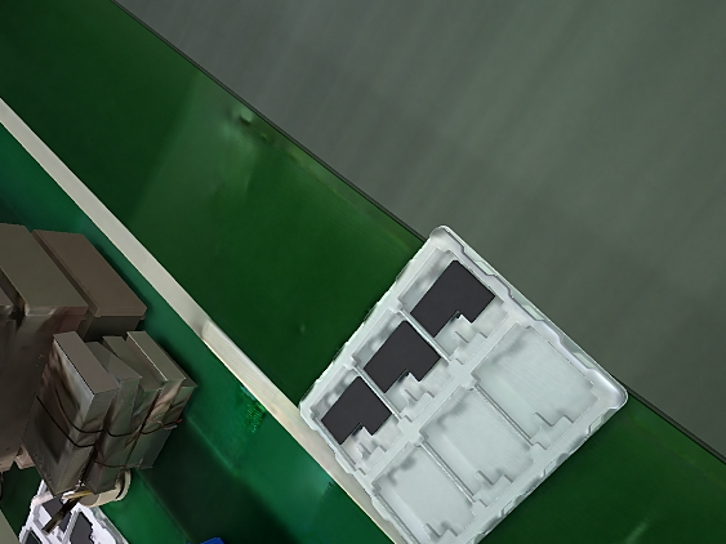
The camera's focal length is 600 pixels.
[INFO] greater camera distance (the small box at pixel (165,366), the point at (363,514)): the small box at pixel (165,366)
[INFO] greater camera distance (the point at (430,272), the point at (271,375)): the point at (271,375)
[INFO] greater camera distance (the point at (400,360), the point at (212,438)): the point at (212,438)
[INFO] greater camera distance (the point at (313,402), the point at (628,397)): the point at (313,402)
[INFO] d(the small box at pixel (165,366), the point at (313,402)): 9.8 inches
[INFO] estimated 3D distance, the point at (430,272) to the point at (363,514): 13.1 inches
